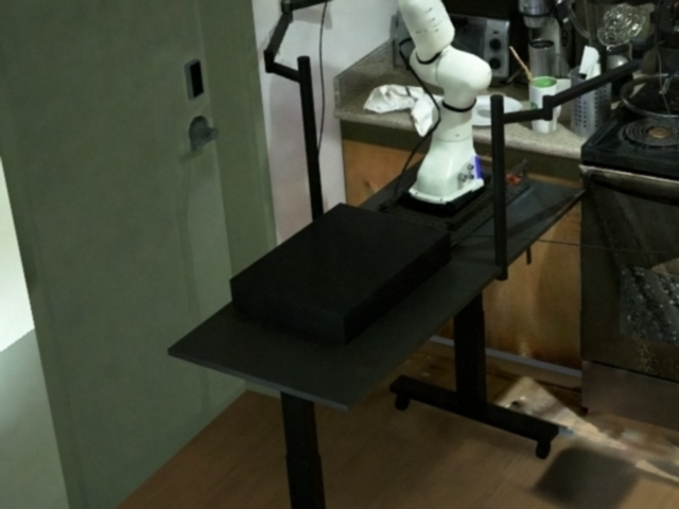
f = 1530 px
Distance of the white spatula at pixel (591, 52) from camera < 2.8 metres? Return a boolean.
False

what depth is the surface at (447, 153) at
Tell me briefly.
Roughly 4.21 metres from the viewpoint.

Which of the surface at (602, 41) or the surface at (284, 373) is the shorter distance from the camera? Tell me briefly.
It's the surface at (284, 373).

